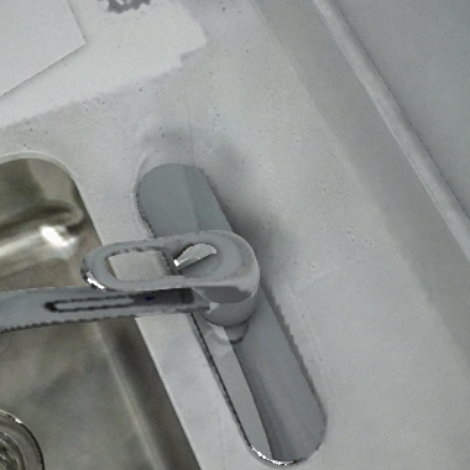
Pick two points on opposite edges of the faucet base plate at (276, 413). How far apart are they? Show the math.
Actual size: about 10.7 cm
Opposite edges: (236, 325), (300, 464)
Apparent size = sqrt((300 - 236)^2 + (464 - 325)^2) = 153 px
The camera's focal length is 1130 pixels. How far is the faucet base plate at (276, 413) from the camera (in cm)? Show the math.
Distance = focal length * actual size / apparent size = 1130 * 10.7 / 153 = 79.0 cm
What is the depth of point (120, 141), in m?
0.905
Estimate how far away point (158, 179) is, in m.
0.874
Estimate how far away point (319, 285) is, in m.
0.841
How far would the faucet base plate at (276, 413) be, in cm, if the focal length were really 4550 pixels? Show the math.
Distance = focal length * actual size / apparent size = 4550 * 10.7 / 153 = 318.2 cm
